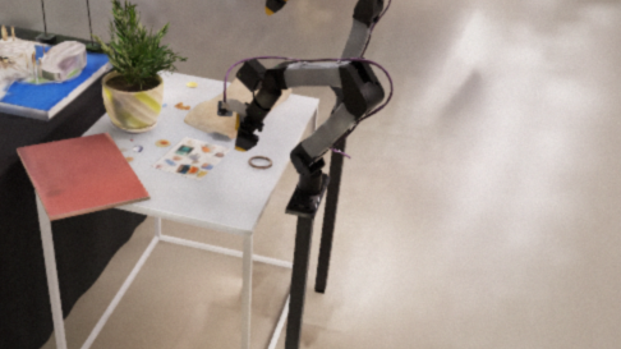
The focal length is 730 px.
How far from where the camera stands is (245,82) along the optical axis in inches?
76.15

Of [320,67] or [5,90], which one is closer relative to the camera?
[320,67]

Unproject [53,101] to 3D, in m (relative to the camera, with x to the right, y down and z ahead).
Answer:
(-0.830, -0.235, 2.351)

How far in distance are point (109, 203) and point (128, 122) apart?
0.384 m

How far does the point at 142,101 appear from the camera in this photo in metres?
2.150

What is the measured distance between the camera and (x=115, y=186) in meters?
1.951

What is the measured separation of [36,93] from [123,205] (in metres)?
0.721

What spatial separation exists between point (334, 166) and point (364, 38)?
1.573ft

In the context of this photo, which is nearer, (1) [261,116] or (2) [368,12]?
(1) [261,116]

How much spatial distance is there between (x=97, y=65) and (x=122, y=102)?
0.550 m

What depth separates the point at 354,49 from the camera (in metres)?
2.292

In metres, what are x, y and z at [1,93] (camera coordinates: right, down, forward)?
(-0.996, -0.260, 2.355)

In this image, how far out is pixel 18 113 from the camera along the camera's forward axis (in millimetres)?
2320

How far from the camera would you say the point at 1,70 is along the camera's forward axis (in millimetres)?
2463

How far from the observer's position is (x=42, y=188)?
6.265ft

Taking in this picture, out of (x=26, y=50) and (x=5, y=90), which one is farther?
(x=26, y=50)

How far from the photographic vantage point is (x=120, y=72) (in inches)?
86.54

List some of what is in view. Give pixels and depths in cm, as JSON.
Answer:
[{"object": "colourful sticker sheet", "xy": [201, 159], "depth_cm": 213.4}, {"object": "green plant", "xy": [138, 102], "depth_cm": 214.6}, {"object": "blue rectangular board", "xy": [33, 69], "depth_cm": 244.5}, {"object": "large red book", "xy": [83, 170], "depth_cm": 200.1}]
